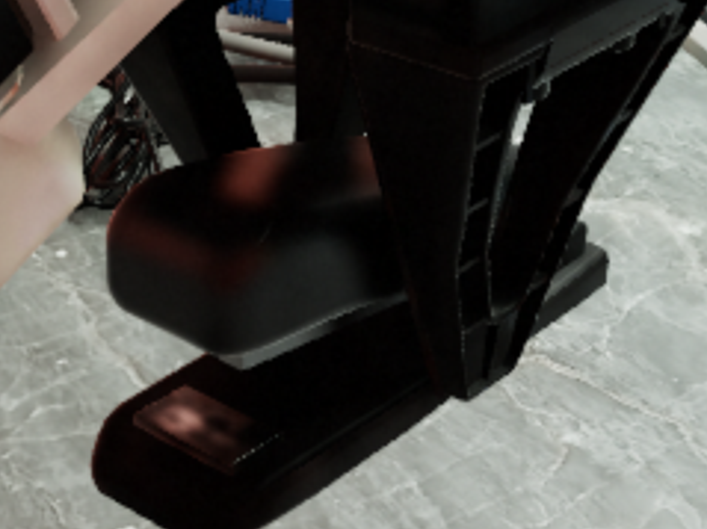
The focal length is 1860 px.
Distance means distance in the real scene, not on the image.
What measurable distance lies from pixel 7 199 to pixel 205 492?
74 mm

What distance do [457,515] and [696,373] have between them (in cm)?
8.2

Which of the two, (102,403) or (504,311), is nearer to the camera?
(504,311)

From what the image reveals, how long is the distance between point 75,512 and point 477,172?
0.612 ft

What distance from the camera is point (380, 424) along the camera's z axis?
0.281 metres

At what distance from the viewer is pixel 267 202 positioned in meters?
0.256

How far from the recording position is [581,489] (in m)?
0.420

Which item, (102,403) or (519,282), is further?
(102,403)

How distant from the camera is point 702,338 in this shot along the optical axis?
47.3 cm

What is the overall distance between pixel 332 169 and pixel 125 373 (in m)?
0.193

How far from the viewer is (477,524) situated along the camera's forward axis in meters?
0.408

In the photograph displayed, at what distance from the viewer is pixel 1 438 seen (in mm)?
433

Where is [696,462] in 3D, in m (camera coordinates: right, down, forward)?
(0.077, 0.045, 0.429)

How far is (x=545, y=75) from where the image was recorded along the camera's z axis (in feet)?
0.795

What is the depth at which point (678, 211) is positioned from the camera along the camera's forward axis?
528mm

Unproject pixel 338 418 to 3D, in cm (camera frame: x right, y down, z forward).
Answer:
(-0.2, 2.3, 27.9)
